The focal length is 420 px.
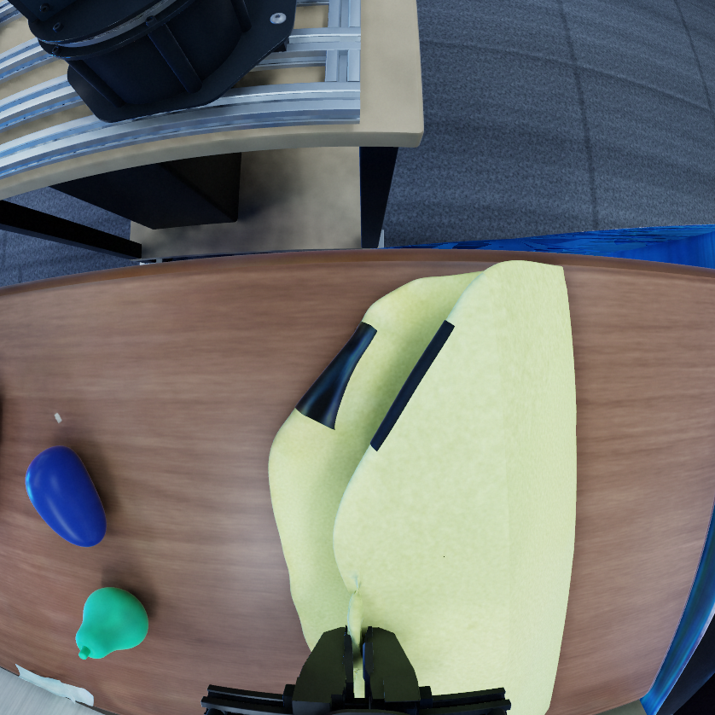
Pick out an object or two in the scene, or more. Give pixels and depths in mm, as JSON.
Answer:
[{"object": "green toy pear", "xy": [101, 623], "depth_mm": 168}]

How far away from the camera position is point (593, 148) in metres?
0.794

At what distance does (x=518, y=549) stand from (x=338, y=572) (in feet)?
0.326

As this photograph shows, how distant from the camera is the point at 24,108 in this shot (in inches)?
7.74

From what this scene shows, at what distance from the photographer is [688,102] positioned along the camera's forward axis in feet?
2.522

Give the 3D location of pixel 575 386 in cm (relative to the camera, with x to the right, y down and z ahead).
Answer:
(10.9, 1.4, 19.1)

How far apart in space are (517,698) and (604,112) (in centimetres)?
113.3

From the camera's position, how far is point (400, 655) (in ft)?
0.396

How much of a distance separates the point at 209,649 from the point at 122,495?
0.373 feet

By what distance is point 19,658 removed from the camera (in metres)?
0.218

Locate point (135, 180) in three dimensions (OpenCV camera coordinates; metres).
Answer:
(-0.264, -0.210, 0.419)

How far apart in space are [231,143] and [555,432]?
239 mm

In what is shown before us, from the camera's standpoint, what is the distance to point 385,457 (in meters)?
0.139

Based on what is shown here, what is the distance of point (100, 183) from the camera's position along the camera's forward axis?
0.409 m

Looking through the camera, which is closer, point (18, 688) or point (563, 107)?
point (18, 688)

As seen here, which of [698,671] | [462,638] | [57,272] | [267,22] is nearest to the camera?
[462,638]

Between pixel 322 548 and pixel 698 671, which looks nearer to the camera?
pixel 322 548

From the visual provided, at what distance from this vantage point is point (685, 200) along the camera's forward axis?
79.7cm
